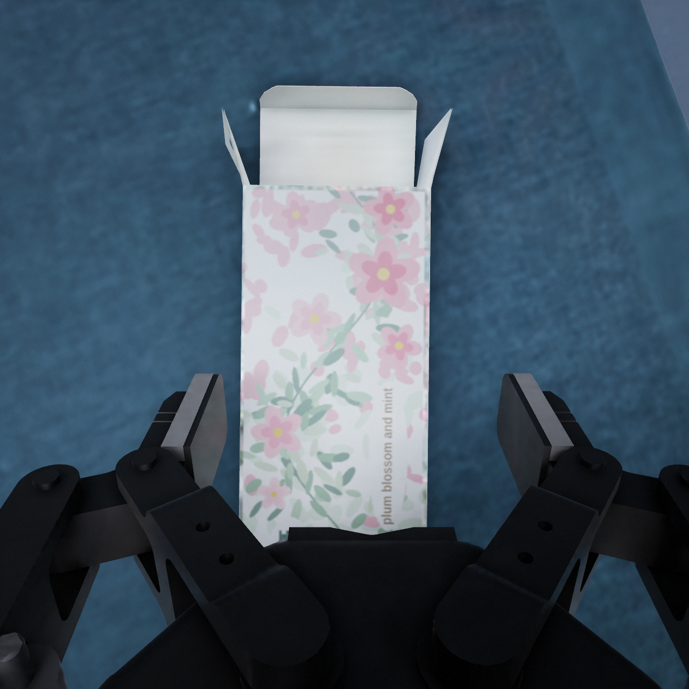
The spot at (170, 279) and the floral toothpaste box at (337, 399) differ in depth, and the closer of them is the floral toothpaste box at (337, 399).
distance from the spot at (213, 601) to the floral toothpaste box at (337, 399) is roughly 10.0 centimeters
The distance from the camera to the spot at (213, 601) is 8.7 centimeters.
